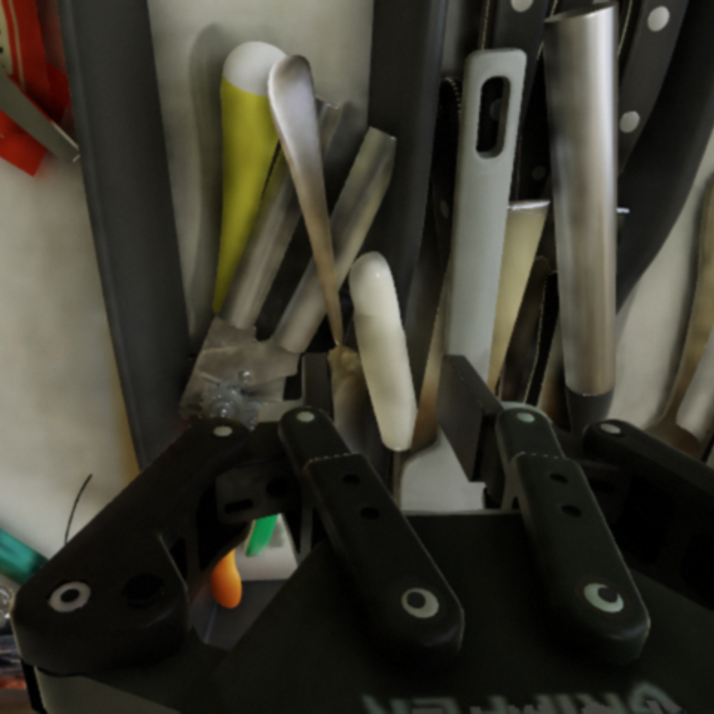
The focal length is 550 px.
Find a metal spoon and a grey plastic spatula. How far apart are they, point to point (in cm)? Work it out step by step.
Metal spoon: at (284, 97), depth ≈ 18.3 cm
Grey plastic spatula: at (473, 247), depth ≈ 21.4 cm
Difference across the image ≈ 8.4 cm
Depth difference = 21.4 − 18.3 = 3.1 cm
Straight-line distance = √(difference across the image² + depth difference²) = √(8.4² + 3.1²) = 9.0 cm
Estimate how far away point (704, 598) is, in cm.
10.5
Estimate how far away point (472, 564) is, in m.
0.088
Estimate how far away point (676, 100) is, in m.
0.206
